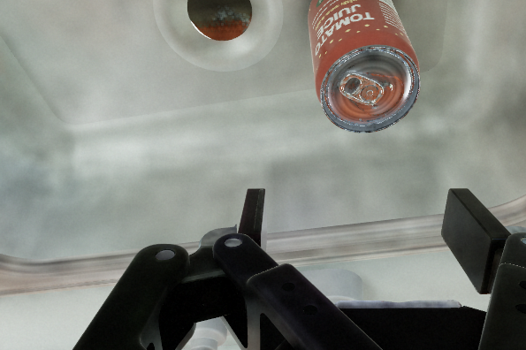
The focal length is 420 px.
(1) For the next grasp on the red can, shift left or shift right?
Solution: right
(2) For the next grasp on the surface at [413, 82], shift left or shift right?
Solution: right
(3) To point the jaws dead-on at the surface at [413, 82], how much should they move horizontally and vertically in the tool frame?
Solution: right by 4.2 cm, up by 3.3 cm
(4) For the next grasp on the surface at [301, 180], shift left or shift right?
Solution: left
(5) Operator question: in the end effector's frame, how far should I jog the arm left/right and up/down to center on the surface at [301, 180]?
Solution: left by 1.5 cm, down by 5.7 cm
